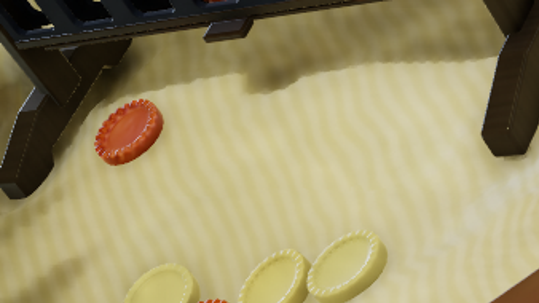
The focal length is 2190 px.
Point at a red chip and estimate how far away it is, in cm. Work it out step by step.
Location: (110, 144)
Edge pixels: (102, 158), (155, 105)
Apparent size = sqrt((155 - 102)**2 + (158 - 105)**2) = 75 px
Actual size ~ 3.2 cm
Depth = focal length * actual size / apparent size = 2190 * 3.2 / 75 = 93.4 cm
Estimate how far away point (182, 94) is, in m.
0.936
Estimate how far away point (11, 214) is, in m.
0.944
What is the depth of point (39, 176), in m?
0.977
